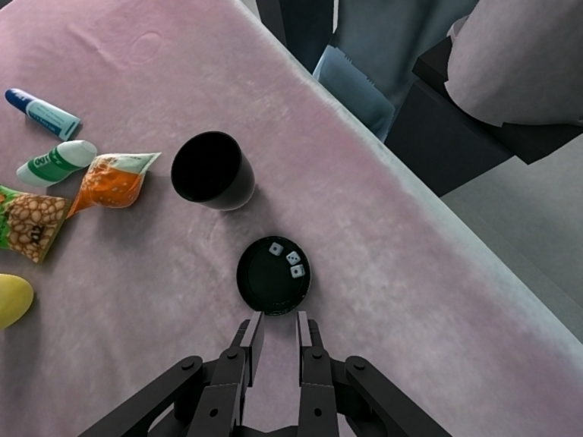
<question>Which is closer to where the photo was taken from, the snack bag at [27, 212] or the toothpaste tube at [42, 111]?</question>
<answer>snack bag</answer>
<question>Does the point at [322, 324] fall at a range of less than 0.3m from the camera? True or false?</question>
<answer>True</answer>
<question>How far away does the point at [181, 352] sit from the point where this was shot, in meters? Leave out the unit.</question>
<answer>0.210</answer>
